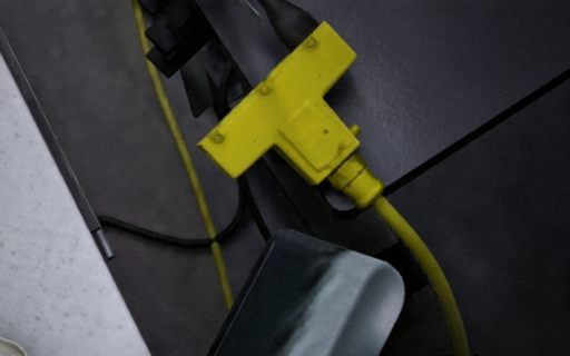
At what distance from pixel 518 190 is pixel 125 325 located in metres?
0.974

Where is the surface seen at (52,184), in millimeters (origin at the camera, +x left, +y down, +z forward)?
(134, 4, 1073)

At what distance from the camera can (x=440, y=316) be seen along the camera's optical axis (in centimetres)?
183.7

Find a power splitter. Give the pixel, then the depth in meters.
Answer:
(290, 89), 1.103 meters

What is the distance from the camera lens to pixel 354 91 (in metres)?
1.146

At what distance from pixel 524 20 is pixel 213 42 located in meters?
0.809

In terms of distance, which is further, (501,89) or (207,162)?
(207,162)

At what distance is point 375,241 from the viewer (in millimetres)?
1863

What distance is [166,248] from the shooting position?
1.957 metres

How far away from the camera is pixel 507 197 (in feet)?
6.415

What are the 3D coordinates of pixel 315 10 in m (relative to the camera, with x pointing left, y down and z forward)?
(-0.019, -0.105, 1.163)

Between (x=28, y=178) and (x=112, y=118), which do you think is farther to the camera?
(x=112, y=118)

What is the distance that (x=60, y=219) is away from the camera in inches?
41.97

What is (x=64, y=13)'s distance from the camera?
2043 millimetres

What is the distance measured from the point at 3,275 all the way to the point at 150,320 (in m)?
0.881

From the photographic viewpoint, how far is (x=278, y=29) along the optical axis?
1.110 meters

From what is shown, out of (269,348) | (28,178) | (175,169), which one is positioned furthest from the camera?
(175,169)

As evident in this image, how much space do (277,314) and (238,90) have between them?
1.284m
